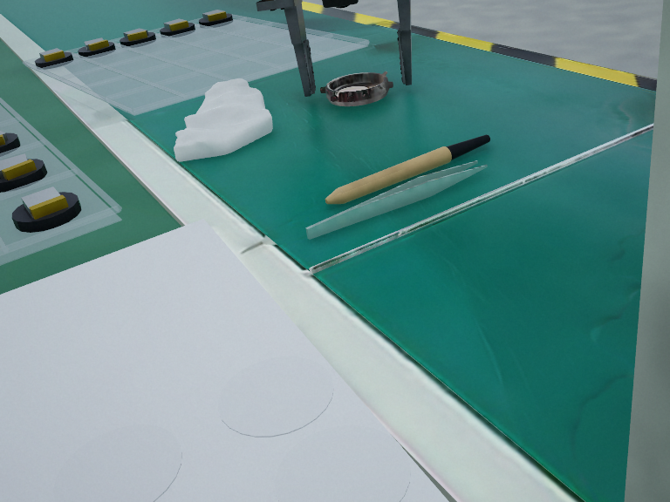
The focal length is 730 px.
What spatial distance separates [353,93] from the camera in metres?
0.530

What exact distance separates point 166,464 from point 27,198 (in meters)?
0.266

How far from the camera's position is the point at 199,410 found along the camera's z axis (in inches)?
10.19

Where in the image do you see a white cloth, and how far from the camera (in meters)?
[217,122], 0.524 meters

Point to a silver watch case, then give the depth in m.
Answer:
(343, 92), 0.532 m

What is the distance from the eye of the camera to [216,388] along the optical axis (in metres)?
0.268

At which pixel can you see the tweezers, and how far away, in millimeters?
(412, 190), 384 millimeters

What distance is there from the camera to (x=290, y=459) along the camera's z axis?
0.232 meters

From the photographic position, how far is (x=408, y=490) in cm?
21.5

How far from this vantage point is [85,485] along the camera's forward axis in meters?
0.235

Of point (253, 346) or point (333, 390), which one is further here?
point (253, 346)

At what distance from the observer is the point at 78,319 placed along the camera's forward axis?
324mm

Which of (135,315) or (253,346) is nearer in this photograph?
(253,346)

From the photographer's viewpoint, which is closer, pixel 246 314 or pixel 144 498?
pixel 144 498

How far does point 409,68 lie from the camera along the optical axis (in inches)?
21.09

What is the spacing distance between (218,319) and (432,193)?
144 mm

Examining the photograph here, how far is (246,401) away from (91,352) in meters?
0.081

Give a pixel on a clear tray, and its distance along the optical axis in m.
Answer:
[26, 193], 0.487 m

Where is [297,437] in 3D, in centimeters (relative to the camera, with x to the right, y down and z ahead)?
(-1.3, 6.1, 24.1)

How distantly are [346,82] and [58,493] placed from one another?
408 millimetres

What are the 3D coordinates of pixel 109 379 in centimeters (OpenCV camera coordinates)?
(-8.7, 5.0, 28.2)
